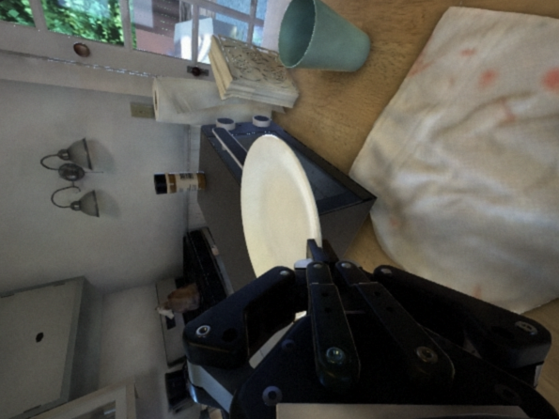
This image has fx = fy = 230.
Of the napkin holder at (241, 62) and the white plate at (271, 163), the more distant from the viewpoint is the napkin holder.
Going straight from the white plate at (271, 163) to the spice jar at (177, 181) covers 32.8 cm.
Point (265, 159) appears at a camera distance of 22.9 cm.
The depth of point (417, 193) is 32.5 cm.
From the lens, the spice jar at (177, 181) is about 47.5 cm away.
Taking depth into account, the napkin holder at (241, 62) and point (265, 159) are 35.9 cm apart.
